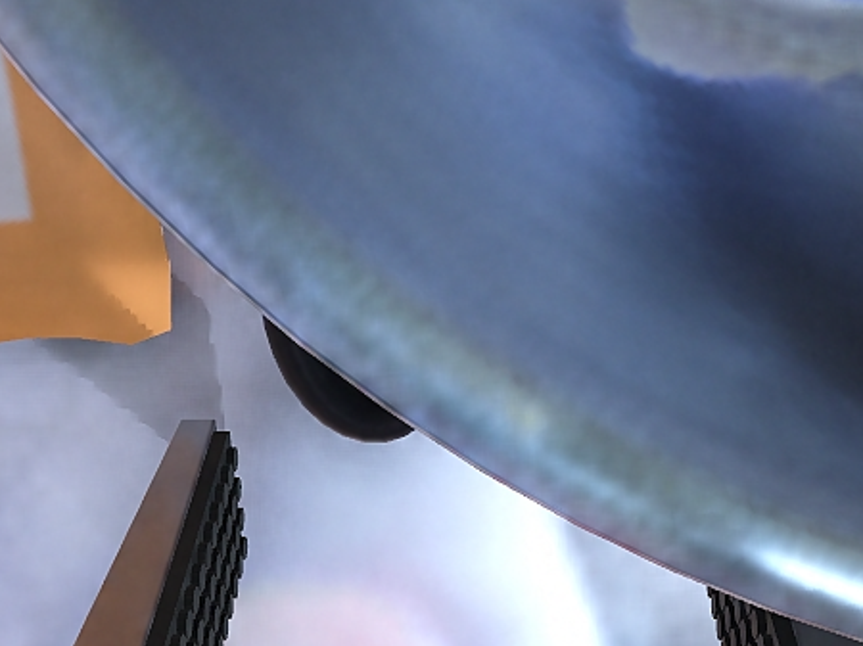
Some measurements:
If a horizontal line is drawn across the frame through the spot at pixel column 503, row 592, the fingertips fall above it.
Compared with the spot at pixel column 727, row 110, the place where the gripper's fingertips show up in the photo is lower.
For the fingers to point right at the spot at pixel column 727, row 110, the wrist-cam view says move up.
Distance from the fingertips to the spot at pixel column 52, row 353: 2.5 inches.
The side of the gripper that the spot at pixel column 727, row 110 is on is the right.
